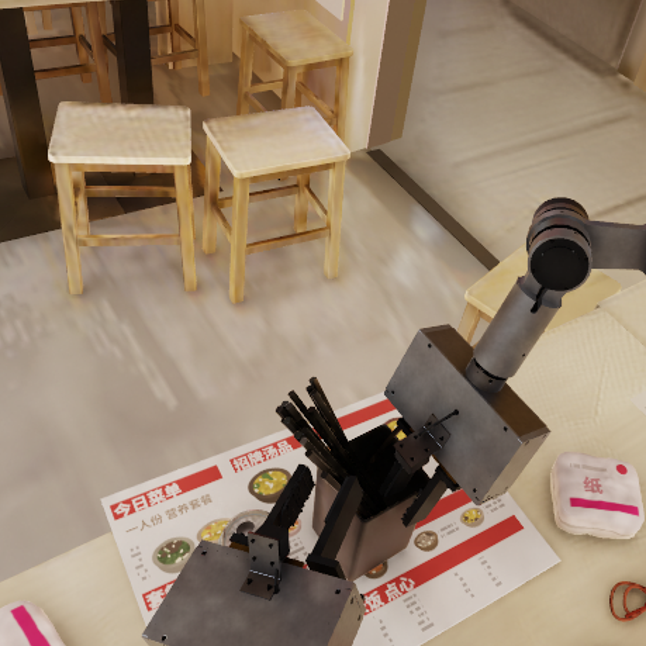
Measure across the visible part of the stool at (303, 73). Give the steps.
True span ~ 38.5 cm
Edge pixels: (239, 67), (349, 78)
Apparent span = sqrt((349 - 239)**2 + (78 - 67)**2) = 111 px
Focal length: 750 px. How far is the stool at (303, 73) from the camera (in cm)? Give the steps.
Depth = focal length * true span / apparent span = 750 * 38.5 / 111 = 260.1 cm
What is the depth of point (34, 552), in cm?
150.2
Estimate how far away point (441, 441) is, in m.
0.68
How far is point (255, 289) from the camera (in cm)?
215.9
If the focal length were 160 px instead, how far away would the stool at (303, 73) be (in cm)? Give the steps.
Depth = focal length * true span / apparent span = 160 * 38.5 / 111 = 55.5 cm
